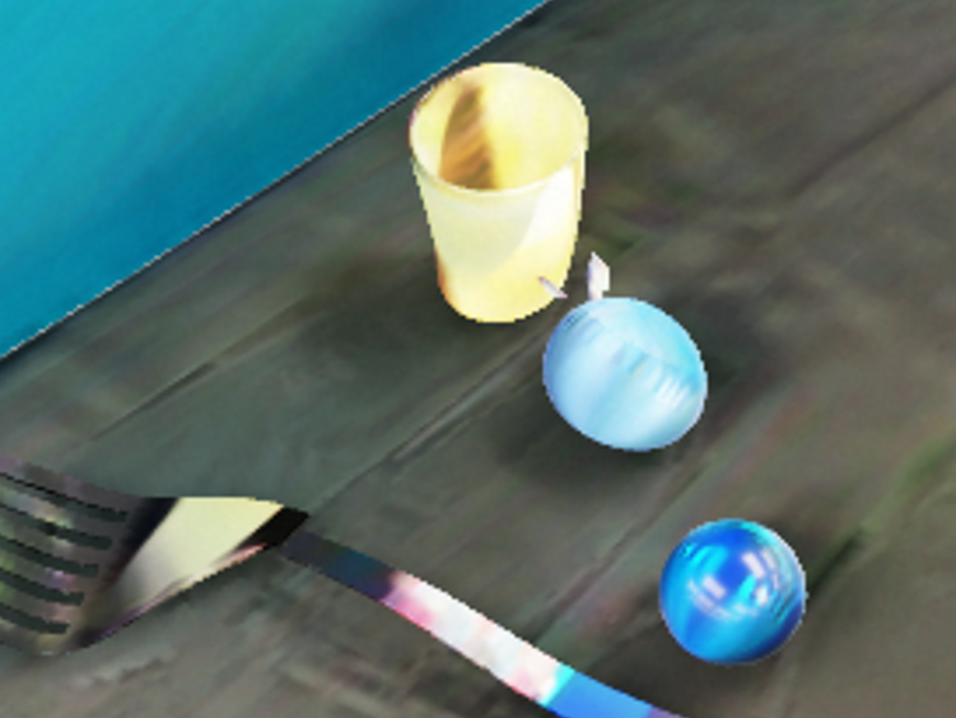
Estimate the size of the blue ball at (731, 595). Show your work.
Physical size ≈ 5.6 cm
Endpoints: (731, 518), (731, 664)
Size in pixels = 664 - 518 = 146 px
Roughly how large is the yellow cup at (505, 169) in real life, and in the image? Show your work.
Physical size ≈ 10.5 cm
Endpoints: (481, 66), (538, 311)
Size in pixels = √((538 - 481)² + (311 - 66)²) = 252 px
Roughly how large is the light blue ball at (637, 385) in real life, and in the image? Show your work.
Physical size ≈ 6.7 cm
Endpoints: (562, 322), (689, 429)
Size in pixels = √((689 - 562)² + (429 - 322)²) = 166 px
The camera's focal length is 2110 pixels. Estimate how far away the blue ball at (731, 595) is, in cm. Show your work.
Depth = focal length · physical size / size in pixels = 2110 · 5.6 / 146 = 80.9 cm
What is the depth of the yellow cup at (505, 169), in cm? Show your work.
Depth = focal length · physical size / size in pixels = 2110 · 10.5 / 252 = 87.9 cm
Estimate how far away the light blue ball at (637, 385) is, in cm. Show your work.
Depth = focal length · physical size / size in pixels = 2110 · 6.7 / 166 = 85.2 cm
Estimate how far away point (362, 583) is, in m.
0.821
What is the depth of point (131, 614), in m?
0.839
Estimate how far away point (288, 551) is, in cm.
83.3
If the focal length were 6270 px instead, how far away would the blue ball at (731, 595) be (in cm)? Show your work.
Depth = focal length · physical size / size in pixels = 6270 · 5.6 / 146 = 240.5 cm
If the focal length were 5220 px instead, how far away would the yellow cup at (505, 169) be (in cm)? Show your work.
Depth = focal length · physical size / size in pixels = 5220 · 10.5 / 252 = 217.5 cm
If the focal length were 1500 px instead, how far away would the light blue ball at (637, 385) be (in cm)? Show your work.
Depth = focal length · physical size / size in pixels = 1500 · 6.7 / 166 = 60.5 cm
